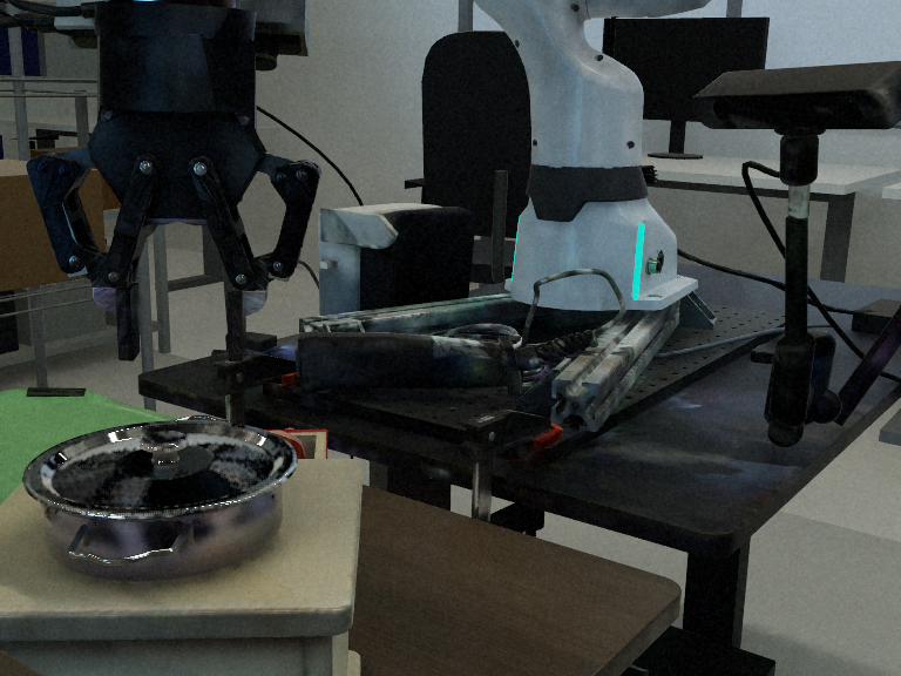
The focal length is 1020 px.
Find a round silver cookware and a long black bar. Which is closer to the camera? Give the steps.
Round silver cookware: at (112, 462), depth ≈ 38.6 cm
Long black bar: at (402, 366), depth ≈ 88.5 cm
Depths: 38.6 < 88.5
Closer: round silver cookware
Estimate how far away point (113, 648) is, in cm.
34.7
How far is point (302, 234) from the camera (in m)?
0.505
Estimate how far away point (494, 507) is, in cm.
244.6
